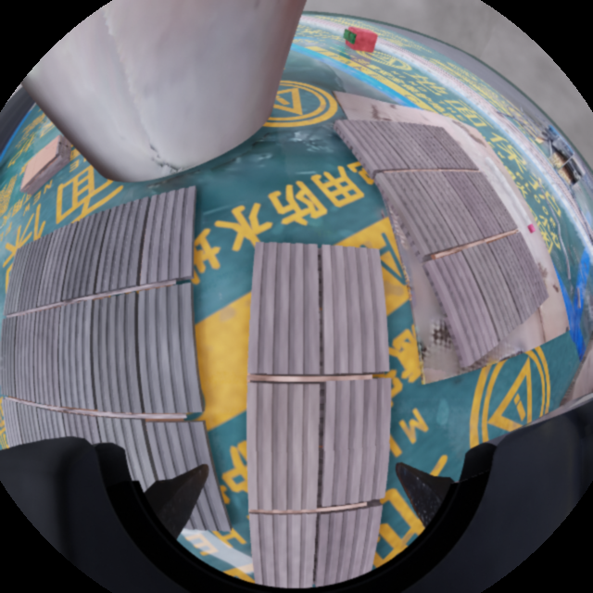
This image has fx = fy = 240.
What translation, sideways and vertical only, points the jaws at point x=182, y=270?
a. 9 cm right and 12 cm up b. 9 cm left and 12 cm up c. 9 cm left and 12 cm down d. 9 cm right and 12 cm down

b

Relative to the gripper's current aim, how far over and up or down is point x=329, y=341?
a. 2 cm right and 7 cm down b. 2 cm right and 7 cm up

b

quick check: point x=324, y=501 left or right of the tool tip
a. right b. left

a

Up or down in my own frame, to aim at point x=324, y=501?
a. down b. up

a

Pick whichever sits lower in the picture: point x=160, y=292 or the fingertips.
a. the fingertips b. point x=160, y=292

a

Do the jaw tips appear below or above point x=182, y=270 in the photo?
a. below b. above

a

